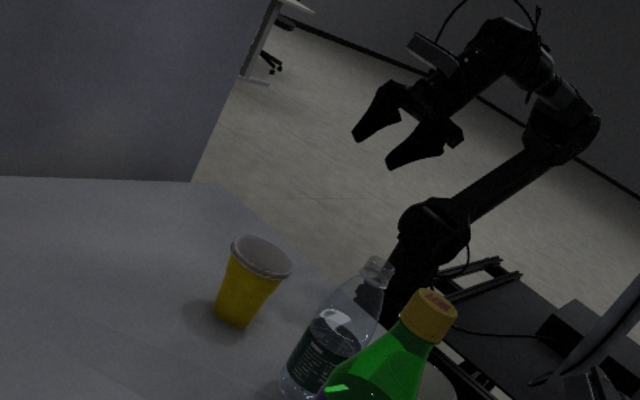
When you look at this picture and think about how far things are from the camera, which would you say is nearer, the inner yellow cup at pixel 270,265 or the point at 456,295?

The inner yellow cup at pixel 270,265

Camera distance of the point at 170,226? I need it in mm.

~827 millimeters

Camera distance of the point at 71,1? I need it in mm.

~725 millimeters

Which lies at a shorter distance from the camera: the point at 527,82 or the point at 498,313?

The point at 527,82

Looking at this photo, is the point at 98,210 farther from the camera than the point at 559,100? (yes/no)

No

